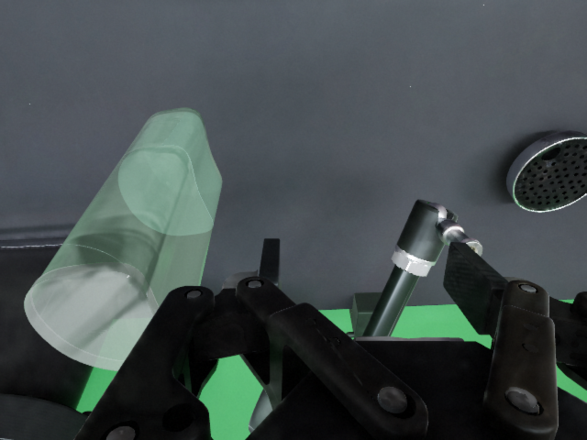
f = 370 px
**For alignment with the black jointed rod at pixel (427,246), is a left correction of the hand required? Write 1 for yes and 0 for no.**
0

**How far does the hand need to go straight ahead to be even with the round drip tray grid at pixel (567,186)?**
8.3 inches along the approach axis.

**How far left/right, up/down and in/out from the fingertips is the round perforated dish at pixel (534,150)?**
Estimate: 8.0 inches to the right, 0.5 inches up and 7.9 inches forward.

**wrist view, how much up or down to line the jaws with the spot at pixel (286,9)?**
Moving 5.1 inches up aligns it.

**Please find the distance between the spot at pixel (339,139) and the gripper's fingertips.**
It measures 9.0 inches.

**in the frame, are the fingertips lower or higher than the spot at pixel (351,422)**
The fingertips are higher in the frame.

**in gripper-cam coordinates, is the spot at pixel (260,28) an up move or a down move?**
Head up to aim at the spot at pixel (260,28).

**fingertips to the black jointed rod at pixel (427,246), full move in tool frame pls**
Measured from the fingertips in the gripper's own frame, the black jointed rod at pixel (427,246) lies 2.6 inches to the right, 1.4 inches down and 3.3 inches forward.

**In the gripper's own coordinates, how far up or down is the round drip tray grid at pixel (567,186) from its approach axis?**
The TCP, moving up or down in the gripper's own frame to center on the round drip tray grid at pixel (567,186), needs to go 1.0 inches down.

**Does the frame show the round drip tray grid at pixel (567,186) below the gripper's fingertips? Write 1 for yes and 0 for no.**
0.

